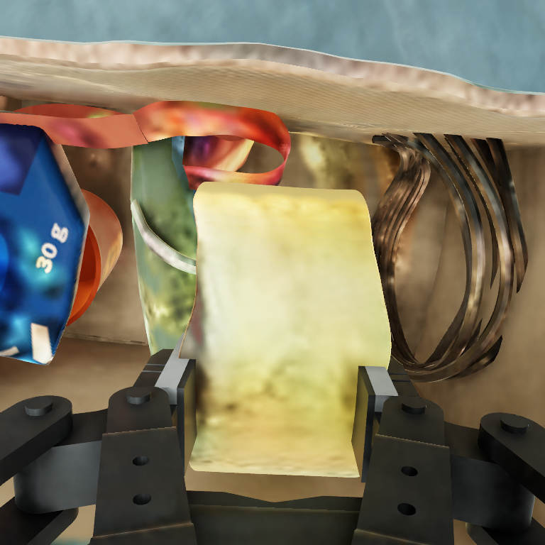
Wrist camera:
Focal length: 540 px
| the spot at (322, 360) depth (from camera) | 13.3 centimetres |
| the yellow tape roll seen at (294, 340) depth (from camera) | 13.4 centimetres |
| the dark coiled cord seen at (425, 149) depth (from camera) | 21.6 centimetres |
